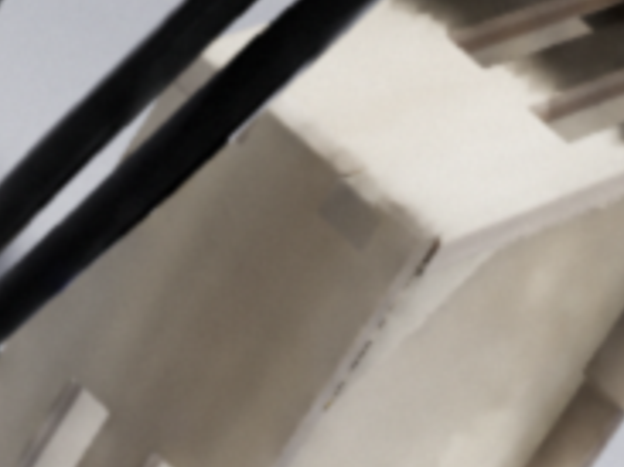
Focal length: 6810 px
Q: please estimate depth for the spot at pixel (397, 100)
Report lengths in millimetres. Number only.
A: 1151
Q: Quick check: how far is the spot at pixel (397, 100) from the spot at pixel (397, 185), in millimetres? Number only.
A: 28
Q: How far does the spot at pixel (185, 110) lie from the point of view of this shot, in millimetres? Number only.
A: 631
